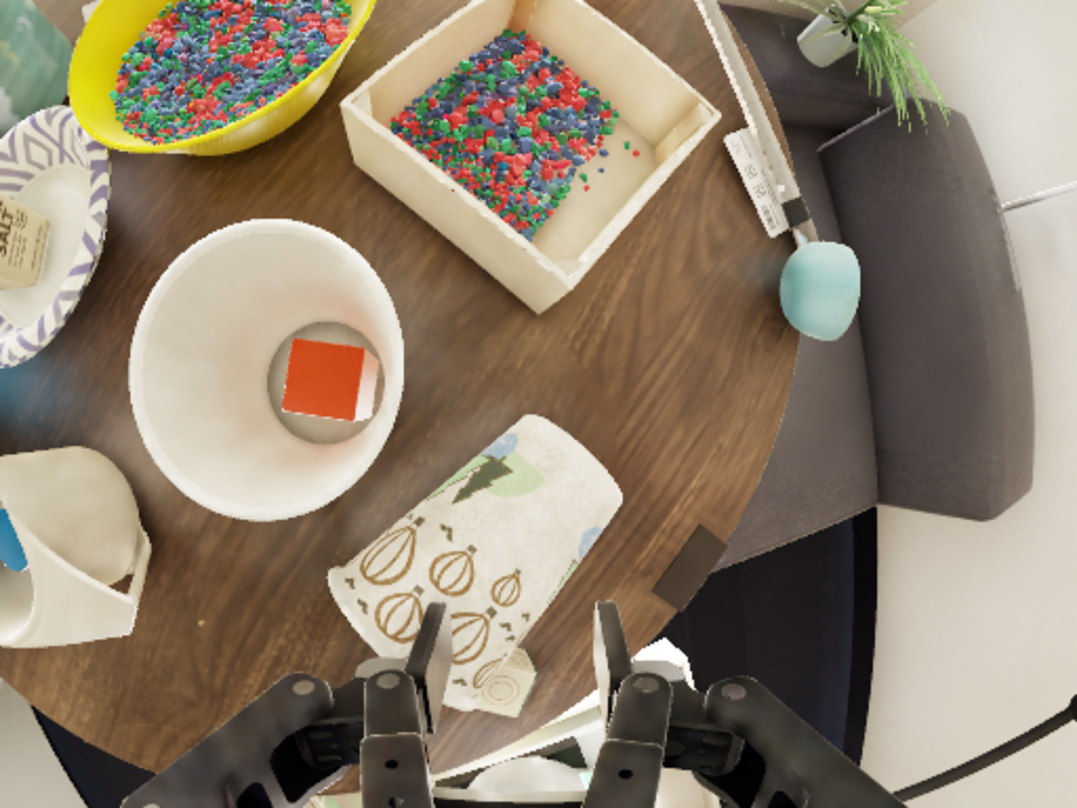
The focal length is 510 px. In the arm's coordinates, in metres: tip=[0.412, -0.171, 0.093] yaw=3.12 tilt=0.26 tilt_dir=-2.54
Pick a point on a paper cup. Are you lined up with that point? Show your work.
Paper cup: pixel (291, 463)
Where the gripper would land: (503, 584)
Gap right in the image ≈ -0.084 m
Gap up in the image ≈ 0.044 m
Image right, in the arm's axes = (cos(yaw), sin(yaw)) = (cos(3.12), sin(3.12)) = (-1.000, 0.022)
Image up, in the arm's axes = (-sin(yaw), cos(yaw)) = (-0.022, -1.000)
Move = gap right × image right + gap up × image up = -0.084 × (-1.000, 0.022) + 0.044 × (-0.022, -1.000) = (0.083, -0.046) m
Target = tip + move = (0.412, -0.171) + (0.083, -0.046) = (0.495, -0.217) m
Length of the move = √(0.083² + (-0.046)²) = 0.095 m
Lined up (within 0.02 m)? 0.095 ≥ 0.02, so no
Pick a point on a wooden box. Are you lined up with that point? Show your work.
Wooden box: pixel (581, 230)
Where the gripper would land: (503, 584)
Gap right in the image ≈ 0.053 m
Gap up in the image ≈ 0.162 m
Image right, in the arm's axes = (cos(yaw), sin(yaw)) = (cos(3.12), sin(3.12)) = (-1.000, 0.022)
Image up, in the arm's axes = (-sin(yaw), cos(yaw)) = (-0.022, -1.000)
Move = gap right × image right + gap up × image up = 0.053 × (-1.000, 0.022) + 0.162 × (-0.022, -1.000) = (-0.057, -0.161) m
Target = tip + move = (0.412, -0.171) + (-0.057, -0.161) = (0.355, -0.332) m
Length of the move = √((-0.057)² + (-0.161)²) = 0.171 m
Lined up (within 0.02 m)? 0.171 ≥ 0.02, so no
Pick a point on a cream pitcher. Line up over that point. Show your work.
Cream pitcher: pixel (87, 503)
Where the gripper would land: (503, 584)
Gap right in the image ≈ -0.194 m
Gap up in the image ≈ 0.023 m
Image right, in the arm's axes = (cos(yaw), sin(yaw)) = (cos(3.12), sin(3.12)) = (-1.000, 0.022)
Image up, in the arm's axes = (-sin(yaw), cos(yaw)) = (-0.022, -1.000)
Move = gap right × image right + gap up × image up = -0.194 × (-1.000, 0.022) + 0.023 × (-0.022, -1.000) = (0.193, -0.027) m
Target = tip + move = (0.412, -0.171) + (0.193, -0.027) = (0.605, -0.198) m
Length of the move = √(0.193² + (-0.027)²) = 0.195 m
Already lined up (within 0.02 m)? 0.195 ≥ 0.02, so no
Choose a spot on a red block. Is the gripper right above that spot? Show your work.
Red block: pixel (352, 390)
Where the gripper would land: (503, 584)
Gap right in the image ≈ -0.056 m
Gap up in the image ≈ 0.074 m
Image right, in the arm's axes = (cos(yaw), sin(yaw)) = (cos(3.12), sin(3.12)) = (-1.000, 0.022)
Image up, in the arm's axes = (-sin(yaw), cos(yaw)) = (-0.022, -1.000)
Move = gap right × image right + gap up × image up = -0.056 × (-1.000, 0.022) + 0.074 × (-0.022, -1.000) = (0.054, -0.075) m
Target = tip + move = (0.412, -0.171) + (0.054, -0.075) = (0.466, -0.246) m
Length of the move = √(0.054² + (-0.075)²) = 0.092 m
Lined up (within 0.02 m)? 0.092 ≥ 0.02, so no
